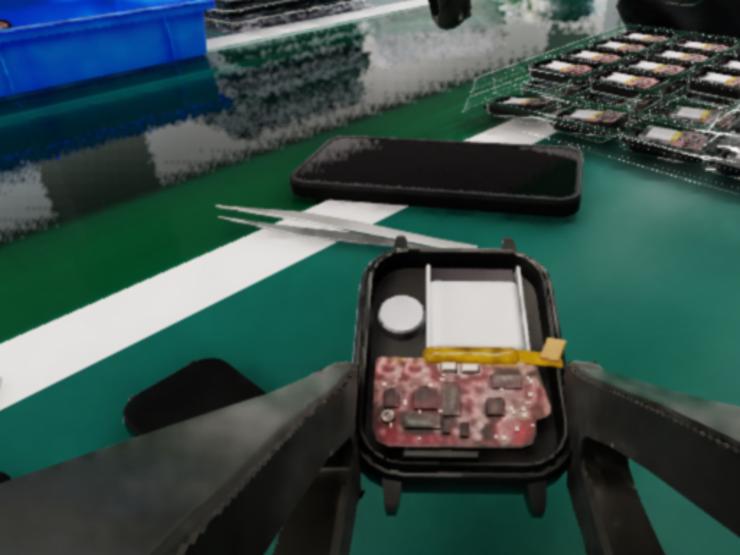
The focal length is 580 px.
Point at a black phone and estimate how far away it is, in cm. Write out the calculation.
Position in the image: (531, 189)
Opposite edges: (297, 167), (582, 182)
Span in the image = sqrt((582 - 297)^2 + (182 - 167)^2) = 285 px
Physical span ≈ 16.4 cm
Depth = focal length * physical span / span in the image = 580 * 16.4 / 285 = 33.4 cm
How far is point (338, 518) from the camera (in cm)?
8.0
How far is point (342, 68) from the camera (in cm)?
57.7
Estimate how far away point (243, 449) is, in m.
0.045
